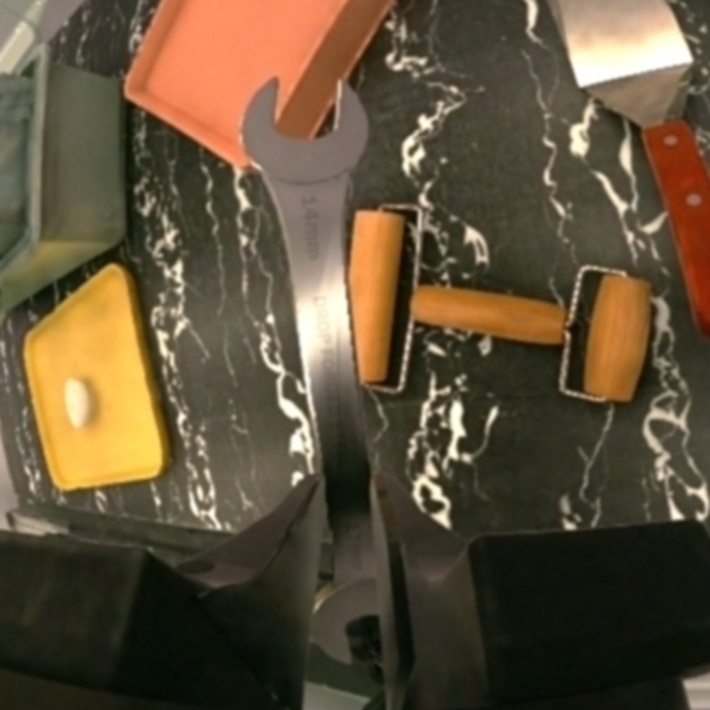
(1) From this vantage point, how far off is the wooden dough roller at (368,259)?
Solution: The depth is 31.1 centimeters.
(2) Checking: how far is the yellow tray at (121,426) from my camera right now?
Solution: It's 52.5 centimeters away.
(3) How do the surface at (528,38) and the silver wrench at (309,183) compare, which is closer to the camera?
Solution: It's the silver wrench at (309,183).
(4) Where along the depth axis is the surface at (661,366), counting from the camera?
Solution: Estimated at 25.0 centimeters.
(5) Tell me how far into the scene the surface at (196,484) sits, measured from the camera.
Solution: 46.8 centimeters, roughly.
